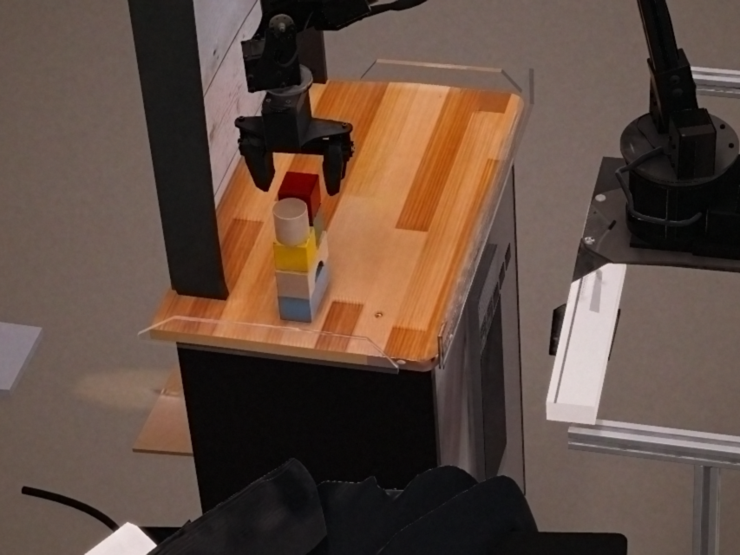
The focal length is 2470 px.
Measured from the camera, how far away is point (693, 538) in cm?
207.7

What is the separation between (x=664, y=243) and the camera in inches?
84.51

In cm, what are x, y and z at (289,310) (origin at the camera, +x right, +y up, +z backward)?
(-7.0, -2.8, -213.3)

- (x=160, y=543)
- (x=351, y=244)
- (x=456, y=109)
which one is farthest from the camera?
(x=456, y=109)

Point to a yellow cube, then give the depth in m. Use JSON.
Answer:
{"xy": [282, 256], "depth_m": 2.094}

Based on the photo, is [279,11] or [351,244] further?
[351,244]

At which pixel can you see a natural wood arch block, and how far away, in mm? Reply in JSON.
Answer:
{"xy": [285, 284], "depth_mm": 2112}

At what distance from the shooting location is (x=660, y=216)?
2.13 metres

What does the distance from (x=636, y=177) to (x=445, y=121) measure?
28.2cm

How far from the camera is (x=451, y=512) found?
1.97 metres

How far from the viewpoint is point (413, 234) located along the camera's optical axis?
2225 mm

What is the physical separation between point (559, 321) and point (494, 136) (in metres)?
0.25

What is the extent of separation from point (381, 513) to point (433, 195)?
1.291ft

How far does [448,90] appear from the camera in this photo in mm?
2396

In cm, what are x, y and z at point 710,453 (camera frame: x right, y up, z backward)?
(27.8, -14.3, -201.0)

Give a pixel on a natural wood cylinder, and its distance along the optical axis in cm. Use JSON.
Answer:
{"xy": [290, 226], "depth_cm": 206.9}

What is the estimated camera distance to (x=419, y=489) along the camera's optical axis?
1.99 meters

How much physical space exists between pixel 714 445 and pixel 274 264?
0.44m

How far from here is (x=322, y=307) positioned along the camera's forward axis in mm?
2154
